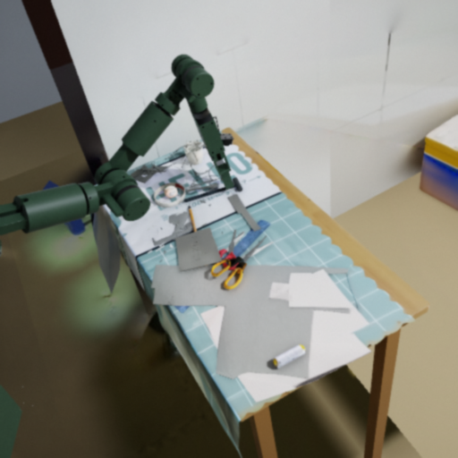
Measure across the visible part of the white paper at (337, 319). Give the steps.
True size ~ 10.2 cm
Edges: (314, 329), (358, 311)
Apparent size = sqrt((358 - 314)**2 + (329 - 311)**2) = 48 px
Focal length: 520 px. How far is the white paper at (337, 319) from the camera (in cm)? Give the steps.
Depth = focal length * true size / apparent size = 520 * 10.2 / 48 = 110.5 cm
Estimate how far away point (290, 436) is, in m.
1.748
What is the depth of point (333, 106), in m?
2.053
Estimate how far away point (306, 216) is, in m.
1.312
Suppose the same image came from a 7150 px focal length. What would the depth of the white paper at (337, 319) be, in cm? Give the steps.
Depth = focal length * true size / apparent size = 7150 * 10.2 / 48 = 1519.4 cm
